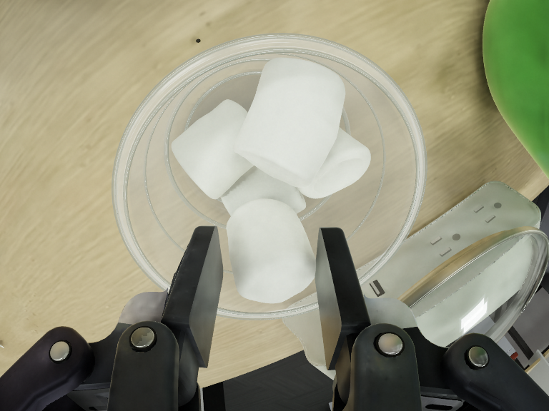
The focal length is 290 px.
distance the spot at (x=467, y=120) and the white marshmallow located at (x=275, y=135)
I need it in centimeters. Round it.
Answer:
14 cm.
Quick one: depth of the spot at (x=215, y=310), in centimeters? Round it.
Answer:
8 cm.
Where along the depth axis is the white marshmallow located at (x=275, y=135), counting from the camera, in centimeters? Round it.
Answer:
7 cm.
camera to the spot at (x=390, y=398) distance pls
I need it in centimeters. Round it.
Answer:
4 cm.
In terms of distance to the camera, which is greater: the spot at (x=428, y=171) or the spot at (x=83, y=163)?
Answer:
The spot at (x=428, y=171).
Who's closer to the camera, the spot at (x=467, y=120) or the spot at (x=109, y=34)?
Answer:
The spot at (x=109, y=34).
